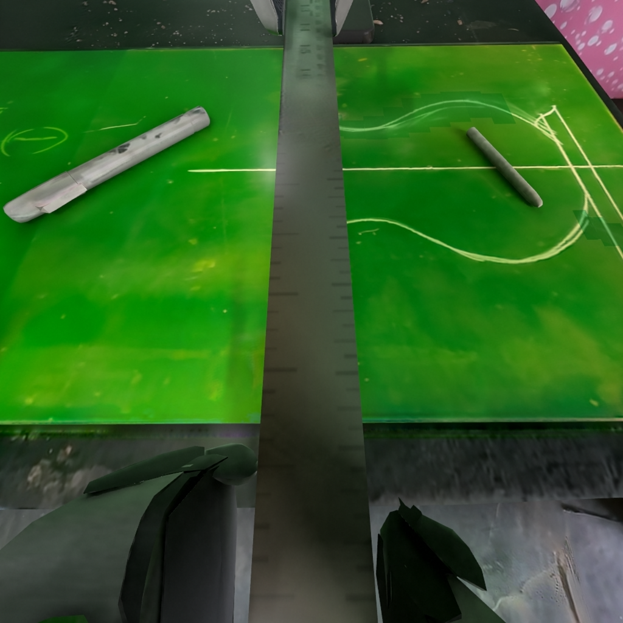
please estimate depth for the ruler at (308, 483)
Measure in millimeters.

Depth: 71 millimetres.

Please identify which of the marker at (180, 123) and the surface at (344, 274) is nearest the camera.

The surface at (344, 274) is in front.

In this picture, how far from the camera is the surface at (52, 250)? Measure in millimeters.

Close to 154 millimetres.

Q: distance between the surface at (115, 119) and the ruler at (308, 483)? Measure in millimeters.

approx 266 millimetres

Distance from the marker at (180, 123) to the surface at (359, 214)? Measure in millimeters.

Estimated: 134 millimetres.

